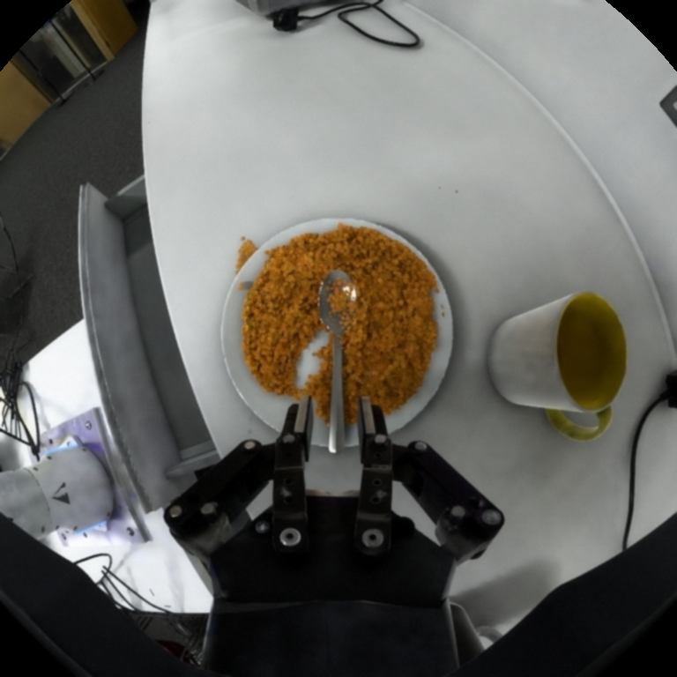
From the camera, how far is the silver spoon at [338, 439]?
0.215 m.
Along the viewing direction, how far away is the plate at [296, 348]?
0.242 m.
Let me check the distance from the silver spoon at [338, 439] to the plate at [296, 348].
0.080 m.
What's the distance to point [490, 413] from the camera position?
0.235 m.
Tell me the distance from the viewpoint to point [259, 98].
0.291 m.
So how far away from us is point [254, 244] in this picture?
0.261 m.
